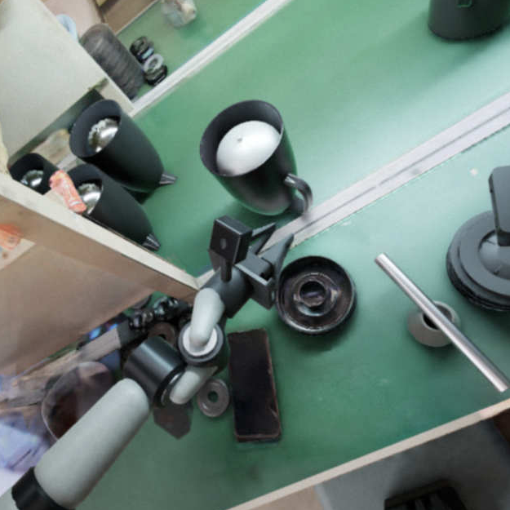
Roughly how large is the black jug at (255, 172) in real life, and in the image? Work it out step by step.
Actual size ≈ 19.1 cm
Endpoints: (228, 107), (273, 215)
Size in pixels = √((273 − 228)² + (215 − 107)²) = 117 px
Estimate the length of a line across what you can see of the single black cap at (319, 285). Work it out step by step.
Actual size ≈ 12.9 cm
Endpoints: (301, 333), (330, 257)
Size in pixels = √((330 − 301)² + (333 − 257)²) = 81 px
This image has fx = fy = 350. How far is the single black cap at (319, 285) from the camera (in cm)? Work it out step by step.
Distance = focal length × actual size / size in pixels = 350 × 12.9 / 81 = 55.7 cm
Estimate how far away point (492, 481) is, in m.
0.772
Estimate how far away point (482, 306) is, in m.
0.467
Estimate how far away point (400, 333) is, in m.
0.501
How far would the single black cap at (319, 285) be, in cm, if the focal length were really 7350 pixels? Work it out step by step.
Distance = focal length × actual size / size in pixels = 7350 × 12.9 / 81 = 1170.6 cm
